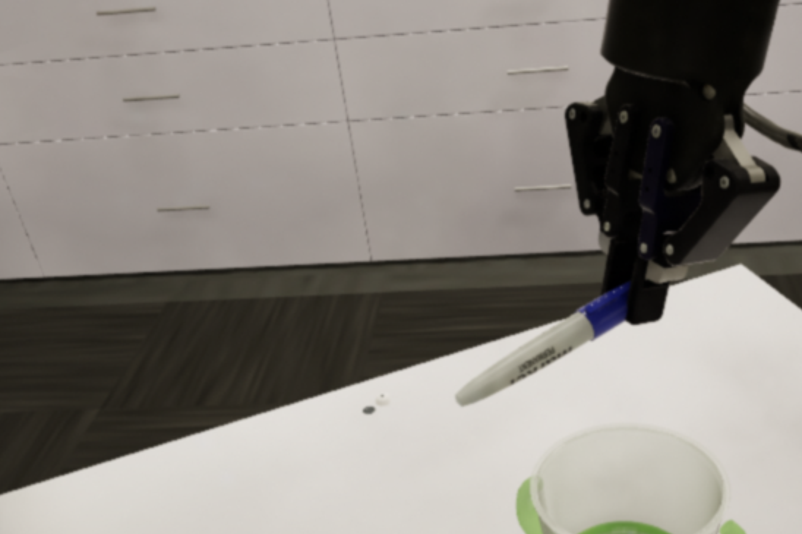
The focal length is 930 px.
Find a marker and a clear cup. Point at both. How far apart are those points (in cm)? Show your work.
Marker: at (483, 384), depth ≈ 46.5 cm
Clear cup: at (594, 483), depth ≈ 47.4 cm
Offset across the image ≈ 7.6 cm
Depth offset = 47.4 - 46.5 = 0.9 cm
Distance = sqrt(offset across the image^2 + depth offset^2) = sqrt(7.6^2 + 0.9^2) = 7.7 cm
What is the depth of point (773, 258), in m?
2.017
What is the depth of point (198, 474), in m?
0.575
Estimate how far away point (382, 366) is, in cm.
182.3
